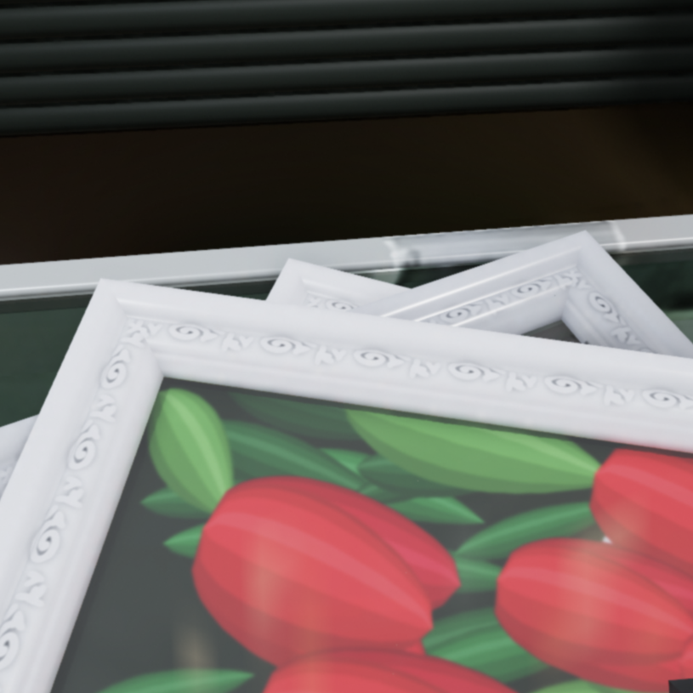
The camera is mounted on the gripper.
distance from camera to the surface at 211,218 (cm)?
203.0 centimeters
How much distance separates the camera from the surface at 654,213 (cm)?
205.4 centimeters
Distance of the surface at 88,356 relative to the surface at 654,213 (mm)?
1890 millimeters
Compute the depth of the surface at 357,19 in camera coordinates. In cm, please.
203.7 centimeters
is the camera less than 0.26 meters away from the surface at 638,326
no
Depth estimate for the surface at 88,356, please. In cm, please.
32.3 centimeters
